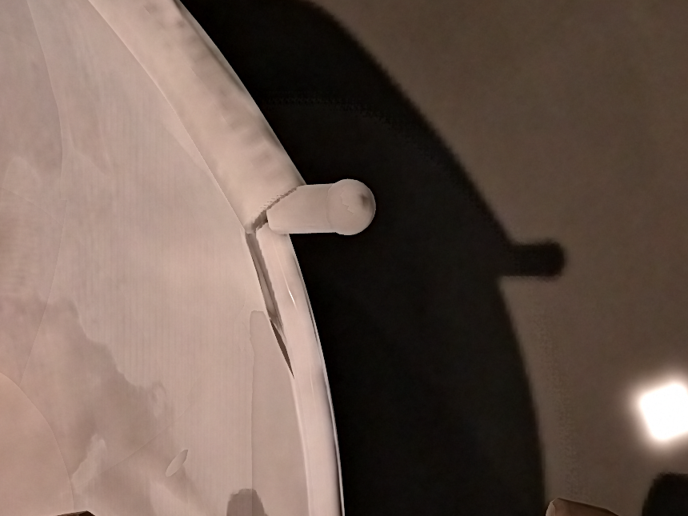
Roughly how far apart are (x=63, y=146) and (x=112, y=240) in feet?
0.084

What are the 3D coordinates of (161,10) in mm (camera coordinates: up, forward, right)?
(42, 162, -31)

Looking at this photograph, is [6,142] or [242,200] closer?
[242,200]

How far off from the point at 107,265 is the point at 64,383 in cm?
3.6

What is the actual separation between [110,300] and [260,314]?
6.6 centimetres

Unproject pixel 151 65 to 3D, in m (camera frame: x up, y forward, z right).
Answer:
(0.033, 0.162, -0.033)

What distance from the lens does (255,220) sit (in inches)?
6.10

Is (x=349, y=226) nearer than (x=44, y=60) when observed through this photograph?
Yes

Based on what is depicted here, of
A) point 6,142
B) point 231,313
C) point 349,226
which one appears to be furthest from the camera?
point 6,142

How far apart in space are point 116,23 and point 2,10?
62 mm

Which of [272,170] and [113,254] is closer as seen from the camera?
[272,170]

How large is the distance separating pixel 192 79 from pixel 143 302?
8.0 cm

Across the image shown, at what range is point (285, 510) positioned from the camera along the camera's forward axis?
176 mm

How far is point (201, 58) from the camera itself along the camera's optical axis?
159 millimetres

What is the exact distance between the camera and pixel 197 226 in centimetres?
19.9

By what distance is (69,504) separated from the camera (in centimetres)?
24.4

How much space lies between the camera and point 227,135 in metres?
0.154

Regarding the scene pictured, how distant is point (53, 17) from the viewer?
202 millimetres

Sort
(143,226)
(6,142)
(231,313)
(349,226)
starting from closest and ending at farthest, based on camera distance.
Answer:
(349,226)
(231,313)
(143,226)
(6,142)

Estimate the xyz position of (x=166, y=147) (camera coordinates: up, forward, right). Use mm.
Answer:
(23, 199, -37)

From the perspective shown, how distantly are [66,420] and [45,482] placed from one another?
0.057ft

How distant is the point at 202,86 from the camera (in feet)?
0.515

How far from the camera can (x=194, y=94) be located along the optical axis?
0.157 metres
